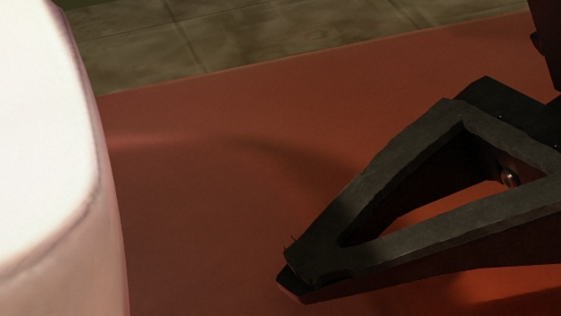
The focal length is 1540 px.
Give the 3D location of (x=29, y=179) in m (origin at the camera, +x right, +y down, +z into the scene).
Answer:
(-0.035, 0.003, 0.216)

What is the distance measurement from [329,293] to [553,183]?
5.1cm

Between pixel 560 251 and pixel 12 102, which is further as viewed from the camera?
pixel 560 251

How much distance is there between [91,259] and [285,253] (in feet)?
0.40

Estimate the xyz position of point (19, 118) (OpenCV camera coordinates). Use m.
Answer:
(-0.040, -0.006, 0.235)

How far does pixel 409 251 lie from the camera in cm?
31.4

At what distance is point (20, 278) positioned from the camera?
7.75 inches

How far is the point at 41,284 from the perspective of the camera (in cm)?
19.9

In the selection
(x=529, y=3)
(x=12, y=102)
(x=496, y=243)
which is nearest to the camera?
(x=12, y=102)

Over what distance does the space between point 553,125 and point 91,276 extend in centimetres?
15.9

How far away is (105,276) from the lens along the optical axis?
0.22m

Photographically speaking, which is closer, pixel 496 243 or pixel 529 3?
pixel 496 243

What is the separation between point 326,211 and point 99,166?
0.12 meters

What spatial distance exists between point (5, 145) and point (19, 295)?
37 mm

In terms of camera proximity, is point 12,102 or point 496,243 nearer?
point 12,102

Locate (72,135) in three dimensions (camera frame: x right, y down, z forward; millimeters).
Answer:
(-31, -3, 228)

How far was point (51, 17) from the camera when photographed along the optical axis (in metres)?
0.28

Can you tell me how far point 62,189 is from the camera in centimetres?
21.3

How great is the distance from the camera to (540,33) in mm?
348

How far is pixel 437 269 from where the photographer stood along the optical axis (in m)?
0.32

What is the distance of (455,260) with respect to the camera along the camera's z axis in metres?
0.32

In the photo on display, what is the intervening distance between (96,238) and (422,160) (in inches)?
5.73

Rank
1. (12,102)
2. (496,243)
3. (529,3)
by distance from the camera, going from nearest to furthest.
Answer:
(12,102)
(496,243)
(529,3)
